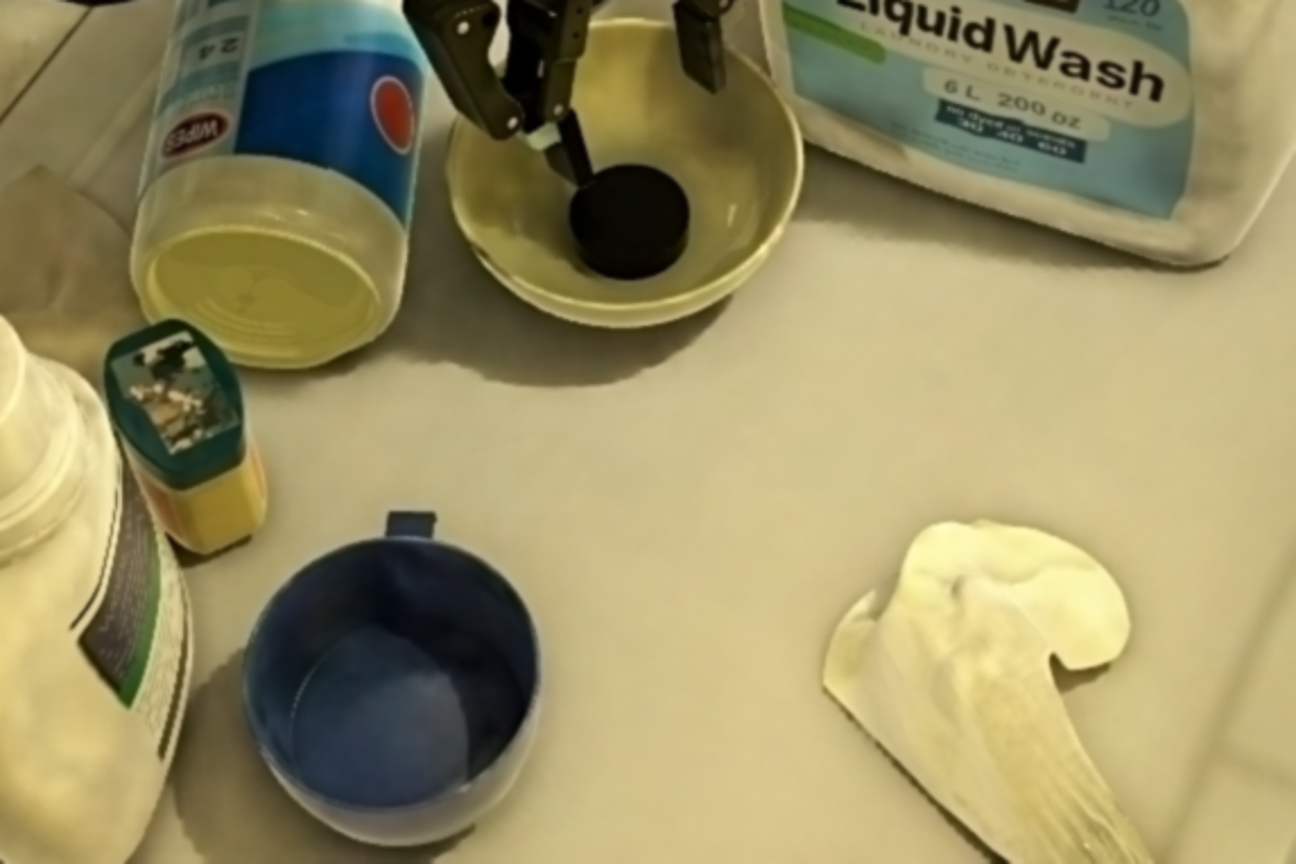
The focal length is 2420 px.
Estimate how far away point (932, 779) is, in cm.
85.3
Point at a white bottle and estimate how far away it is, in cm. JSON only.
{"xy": [16, 650], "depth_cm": 75.8}
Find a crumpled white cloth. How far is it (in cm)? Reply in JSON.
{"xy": [982, 598], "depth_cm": 84.7}
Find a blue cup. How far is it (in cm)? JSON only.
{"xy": [428, 727], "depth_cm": 88.8}
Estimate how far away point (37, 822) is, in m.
0.804
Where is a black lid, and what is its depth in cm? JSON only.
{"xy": [629, 225], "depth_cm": 98.0}
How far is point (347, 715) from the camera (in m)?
0.894
